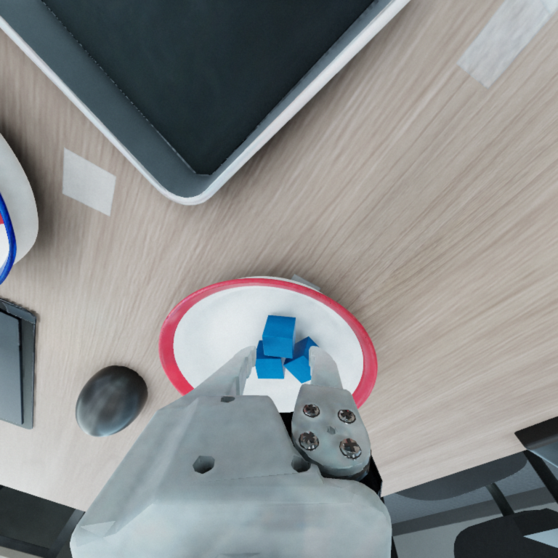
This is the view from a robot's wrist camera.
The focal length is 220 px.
How much is the distance from the mouse at (119,405) to the blue block at (276,328)?
[a] 0.177 metres
[b] 0.086 metres
[c] 0.124 metres
a
How much is the distance from the grey tray at (147,148) to the spot at pixel (171,100)?
[a] 0.050 metres
[b] 0.098 metres
[c] 0.026 metres
[d] 0.190 metres
c
How much is the distance from the spot at pixel (368,488) to the spot at pixel (114,261)?
[a] 0.345 metres
[b] 0.186 metres
b
